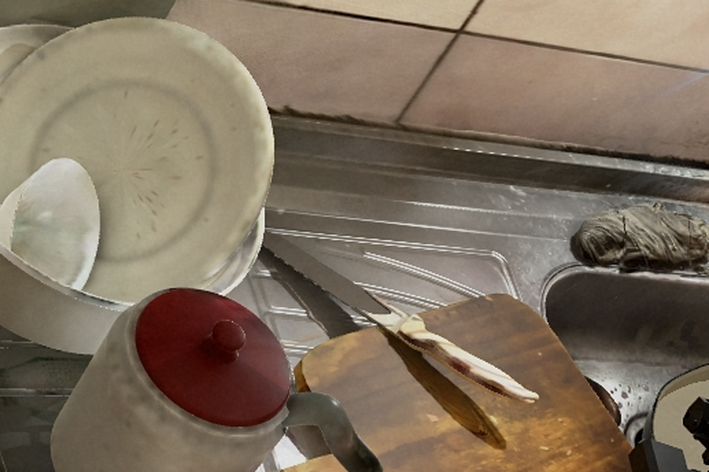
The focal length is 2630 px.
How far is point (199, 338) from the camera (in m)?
1.971
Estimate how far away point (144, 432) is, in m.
1.946
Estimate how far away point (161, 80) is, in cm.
219.3
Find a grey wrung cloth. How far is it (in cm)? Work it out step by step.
Location: (675, 235)
Opposite edges: (641, 265), (644, 204)
Apparent size = sqrt((644 - 641)^2 + (265 - 204)^2) = 61 px
Actual size: about 6.1 cm
Depth = focal length * actual size / apparent size = 2630 * 6.1 / 61 = 263.0 cm
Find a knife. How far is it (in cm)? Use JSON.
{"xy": [369, 309], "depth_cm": 235.4}
